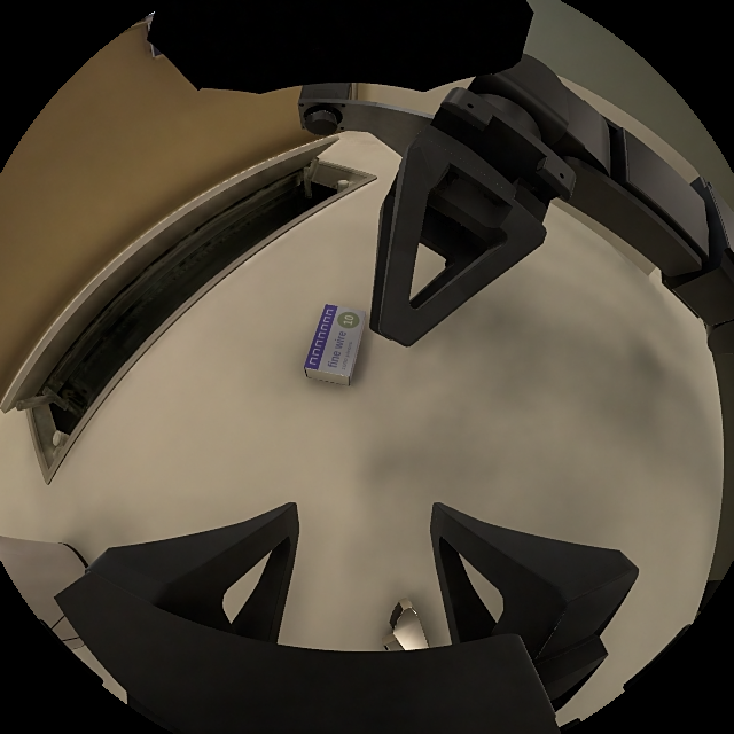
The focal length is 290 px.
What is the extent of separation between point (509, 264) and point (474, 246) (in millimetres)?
56

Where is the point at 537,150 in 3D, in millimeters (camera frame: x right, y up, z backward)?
(67, 85, -75)

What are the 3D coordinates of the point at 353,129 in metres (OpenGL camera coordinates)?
(-0.007, 0.133, -0.121)

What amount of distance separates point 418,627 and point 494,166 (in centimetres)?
22.7

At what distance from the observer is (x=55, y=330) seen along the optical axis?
12.8 cm

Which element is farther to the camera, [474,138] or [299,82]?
[474,138]

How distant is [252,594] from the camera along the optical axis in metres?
0.066

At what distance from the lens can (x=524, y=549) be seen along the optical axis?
4.3 centimetres

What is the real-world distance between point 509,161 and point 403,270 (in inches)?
2.86

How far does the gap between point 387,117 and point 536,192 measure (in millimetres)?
82

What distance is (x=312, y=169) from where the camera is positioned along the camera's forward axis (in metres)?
0.324

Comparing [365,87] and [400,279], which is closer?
[400,279]

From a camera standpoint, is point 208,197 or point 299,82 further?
point 208,197

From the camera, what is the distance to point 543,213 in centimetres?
9.7

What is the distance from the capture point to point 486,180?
86 millimetres

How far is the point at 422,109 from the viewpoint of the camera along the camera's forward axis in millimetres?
348

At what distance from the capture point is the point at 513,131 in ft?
0.240
